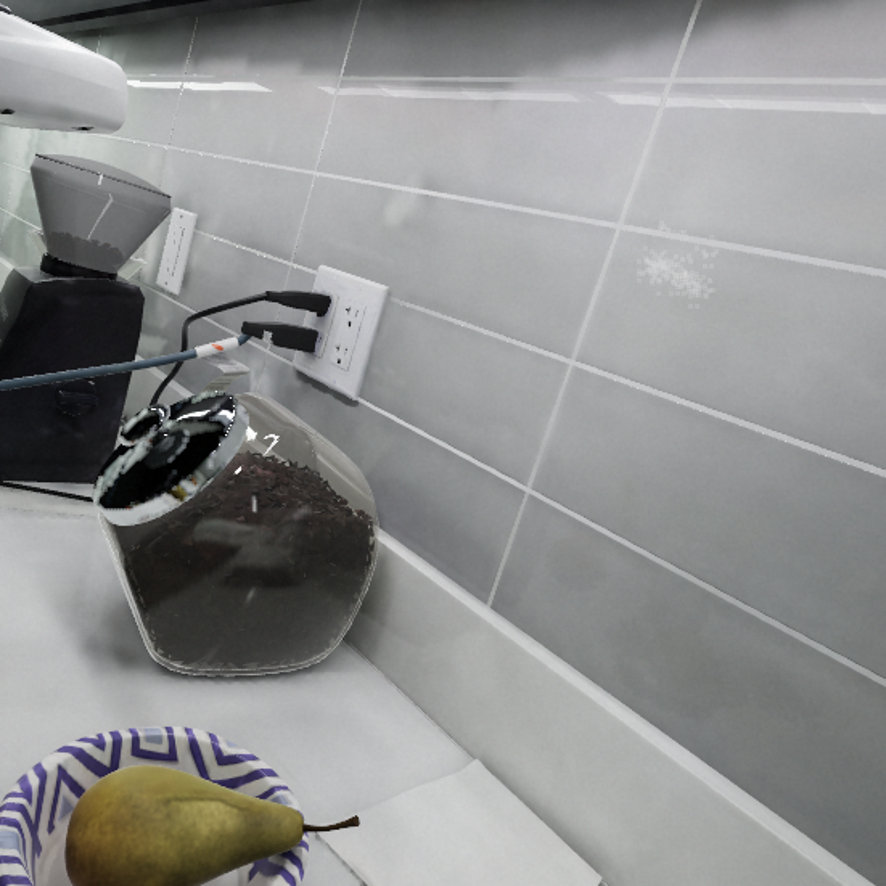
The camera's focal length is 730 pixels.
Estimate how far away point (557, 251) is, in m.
0.561
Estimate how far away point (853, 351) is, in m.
0.410
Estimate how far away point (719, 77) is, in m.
0.480
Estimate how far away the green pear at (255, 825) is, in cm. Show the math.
Real size ≈ 13.5 cm
Edge pixels: (67, 825), (358, 825)
Apparent size = 358 − 67 = 291 px
Distance from the camera = focal length × real size / apparent size = 730 × 13.5 / 291 = 33.9 cm
